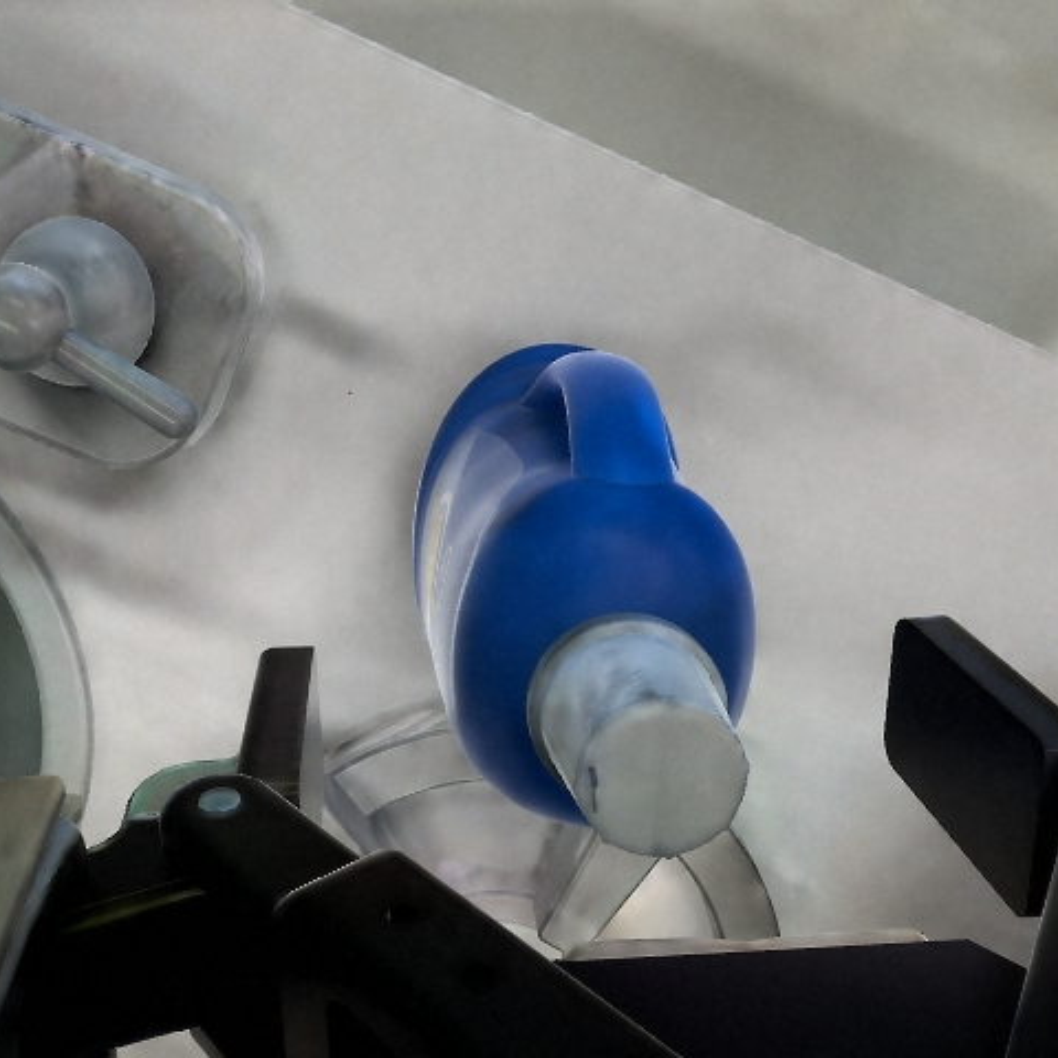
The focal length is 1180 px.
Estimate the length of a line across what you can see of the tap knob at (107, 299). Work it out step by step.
Actual span ≈ 2.8 cm
Opposite edges: (72, 385), (130, 244)
Span in pixels = √((130 - 72)² + (385 - 244)²) = 152 px
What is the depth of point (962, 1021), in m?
0.09
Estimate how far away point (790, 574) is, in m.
0.25
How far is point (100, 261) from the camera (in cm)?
20.4
